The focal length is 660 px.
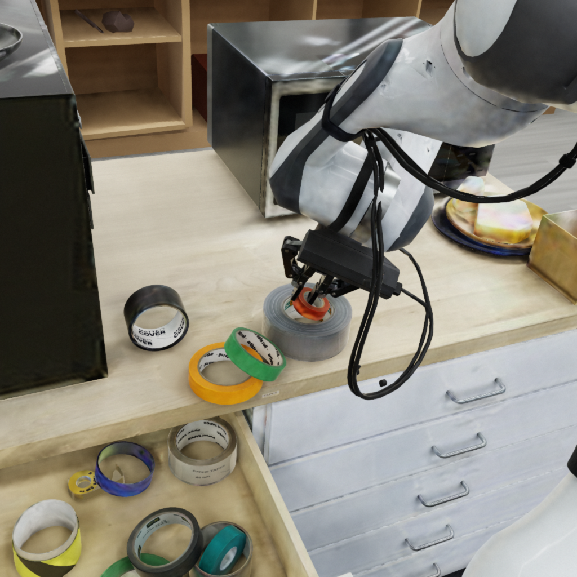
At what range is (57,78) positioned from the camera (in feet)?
2.43

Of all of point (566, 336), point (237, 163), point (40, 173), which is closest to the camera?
point (40, 173)

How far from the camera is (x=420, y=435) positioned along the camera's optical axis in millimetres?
1173

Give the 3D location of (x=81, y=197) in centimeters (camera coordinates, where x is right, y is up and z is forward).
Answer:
(-24.0, 10.6, 77.1)

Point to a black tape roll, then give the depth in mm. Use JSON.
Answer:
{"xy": [178, 324], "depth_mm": 1008}

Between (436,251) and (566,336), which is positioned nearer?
(566,336)

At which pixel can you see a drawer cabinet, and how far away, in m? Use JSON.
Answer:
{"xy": [299, 430], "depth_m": 1.034}

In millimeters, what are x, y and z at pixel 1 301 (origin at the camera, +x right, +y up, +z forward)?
(-349, -16, 807)

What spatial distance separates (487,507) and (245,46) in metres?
1.09

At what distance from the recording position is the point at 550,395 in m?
1.27

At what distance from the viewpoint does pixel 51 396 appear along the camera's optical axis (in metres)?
0.90

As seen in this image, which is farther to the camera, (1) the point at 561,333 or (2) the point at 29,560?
(1) the point at 561,333

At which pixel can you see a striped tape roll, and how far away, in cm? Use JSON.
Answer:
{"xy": [51, 512], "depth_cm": 89.3}

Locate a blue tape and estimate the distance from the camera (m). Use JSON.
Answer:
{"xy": [124, 449], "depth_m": 1.010}

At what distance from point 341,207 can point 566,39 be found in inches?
15.84

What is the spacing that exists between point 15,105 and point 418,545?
3.865 feet

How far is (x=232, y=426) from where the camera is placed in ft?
3.36

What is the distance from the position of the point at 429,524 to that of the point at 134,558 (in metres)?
0.75

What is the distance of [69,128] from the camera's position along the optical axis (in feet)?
2.36

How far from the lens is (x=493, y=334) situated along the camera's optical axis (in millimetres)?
1086

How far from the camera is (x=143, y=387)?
36.64 inches
